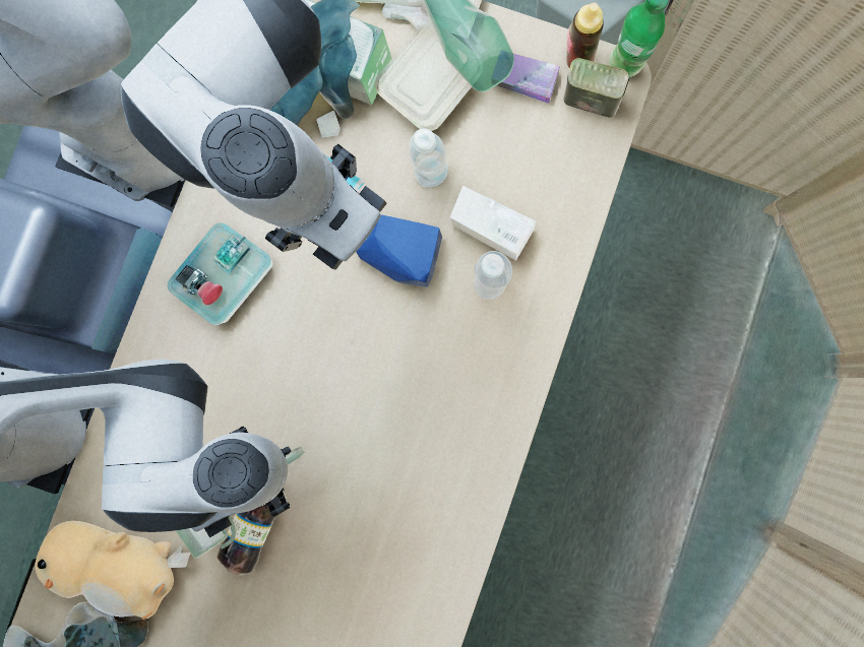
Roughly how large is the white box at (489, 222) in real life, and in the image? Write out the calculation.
Actual span ≈ 13.3 cm
Edges: (454, 205), (527, 241)
Span in the image = √((527 - 454)² + (241 - 205)²) = 81 px
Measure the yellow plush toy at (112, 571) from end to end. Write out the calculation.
Actual span ≈ 20.0 cm
Edges: (37, 555), (172, 585)
Span in the image = √((172 - 37)² + (585 - 555)²) = 138 px
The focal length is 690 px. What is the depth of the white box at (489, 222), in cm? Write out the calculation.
Distance = focal length × actual span / span in the image = 690 × 13.3 / 81 = 113.3 cm
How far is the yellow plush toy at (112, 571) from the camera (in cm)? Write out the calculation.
Distance = focal length × actual span / span in the image = 690 × 20.0 / 138 = 100.0 cm
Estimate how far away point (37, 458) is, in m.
1.039
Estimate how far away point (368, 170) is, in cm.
117.3
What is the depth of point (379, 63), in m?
1.137
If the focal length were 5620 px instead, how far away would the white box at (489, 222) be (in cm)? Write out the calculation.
Distance = focal length × actual span / span in the image = 5620 × 13.3 / 81 = 922.8 cm
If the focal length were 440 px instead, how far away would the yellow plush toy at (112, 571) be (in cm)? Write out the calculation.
Distance = focal length × actual span / span in the image = 440 × 20.0 / 138 = 63.8 cm
